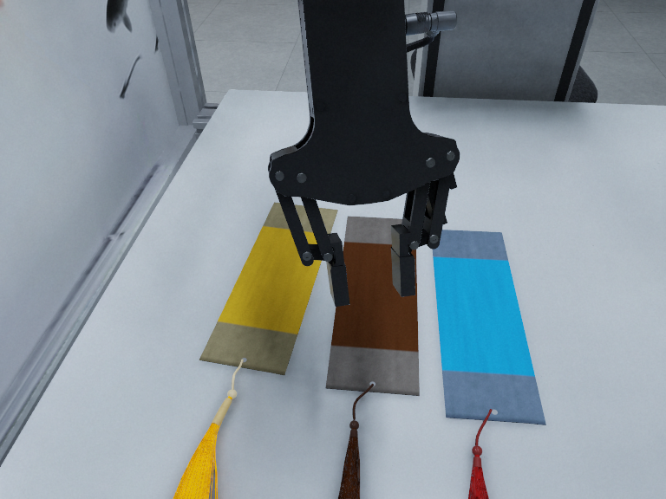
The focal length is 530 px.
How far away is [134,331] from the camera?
443 mm

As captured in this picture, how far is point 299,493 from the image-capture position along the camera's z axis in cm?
34.2

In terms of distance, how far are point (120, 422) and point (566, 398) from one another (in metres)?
0.328

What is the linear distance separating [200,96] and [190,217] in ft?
0.986

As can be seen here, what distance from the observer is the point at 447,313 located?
0.449m

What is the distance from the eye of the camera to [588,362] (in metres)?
0.412

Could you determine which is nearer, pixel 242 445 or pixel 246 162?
pixel 242 445

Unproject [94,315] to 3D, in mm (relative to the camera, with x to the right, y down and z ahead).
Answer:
(-207, 58, 456)

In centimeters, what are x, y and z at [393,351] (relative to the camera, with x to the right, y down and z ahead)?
(4.8, 8.2, 42.1)

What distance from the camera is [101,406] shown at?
1.282 ft

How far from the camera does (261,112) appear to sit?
2.363 feet

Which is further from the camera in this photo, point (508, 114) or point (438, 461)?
point (508, 114)

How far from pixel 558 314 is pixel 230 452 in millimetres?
290

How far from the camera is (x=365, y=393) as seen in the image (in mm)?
393

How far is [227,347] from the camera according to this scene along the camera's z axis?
0.426 meters

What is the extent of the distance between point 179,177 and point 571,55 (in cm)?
56.2

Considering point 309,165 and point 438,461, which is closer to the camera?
point 309,165
